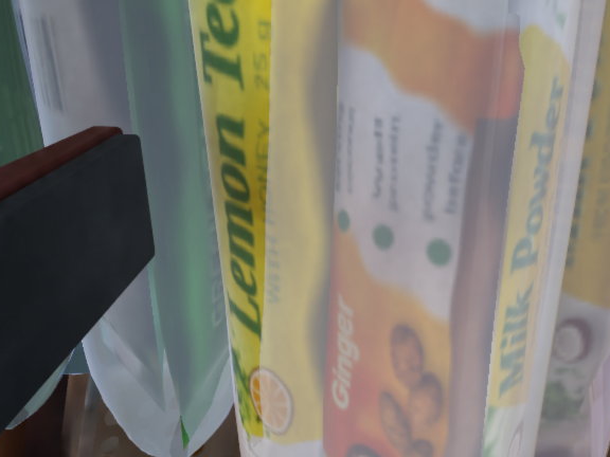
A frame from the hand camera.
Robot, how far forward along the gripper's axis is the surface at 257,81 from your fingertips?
21 mm
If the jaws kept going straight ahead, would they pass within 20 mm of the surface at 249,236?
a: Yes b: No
b: No
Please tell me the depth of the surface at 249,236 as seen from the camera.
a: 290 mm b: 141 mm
b: 141 mm
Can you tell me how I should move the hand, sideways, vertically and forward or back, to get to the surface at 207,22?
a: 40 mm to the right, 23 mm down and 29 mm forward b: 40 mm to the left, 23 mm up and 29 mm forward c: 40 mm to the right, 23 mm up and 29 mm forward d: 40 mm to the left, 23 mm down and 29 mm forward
b: 40 mm to the left, 23 mm up and 29 mm forward
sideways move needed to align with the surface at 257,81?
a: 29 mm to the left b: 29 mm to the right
a: 29 mm to the left
